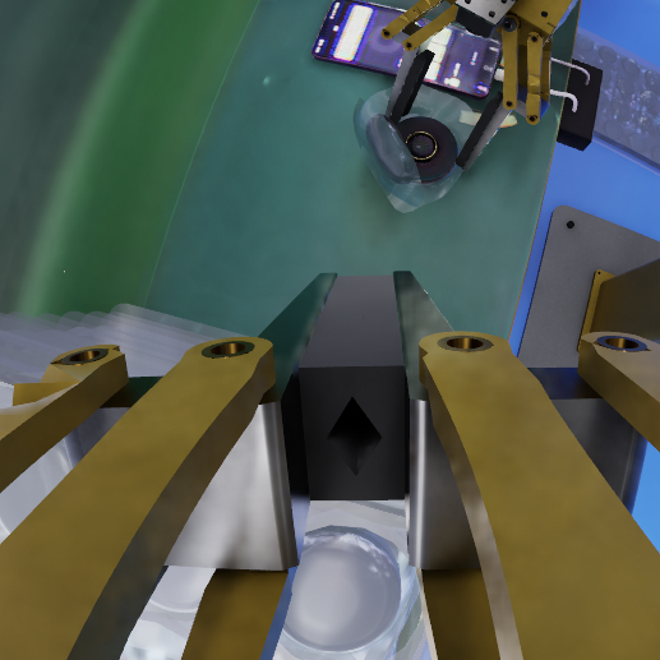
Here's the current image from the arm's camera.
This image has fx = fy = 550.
Question: Not the pixel distance, the real one: how far is pixel (230,513) from pixel (129,141)?
Answer: 18.6 inches

Question: Pixel (401,314) is how far from the camera?
Answer: 3.6 inches

Question: Depth estimate for pixel (301,153), please.
Answer: 17.4 inches

Question: please estimate depth for pixel (476,24)
Answer: 11.4 inches

Question: Depth of pixel (258,478) from the viewer?
Answer: 2.3 inches

Question: what is distance of pixel (129,141) to the camera
Answer: 18.0 inches

Question: Which is at a greater distance from the camera, pixel (230,513) or pixel (590,86)?
Answer: Pixel (590,86)

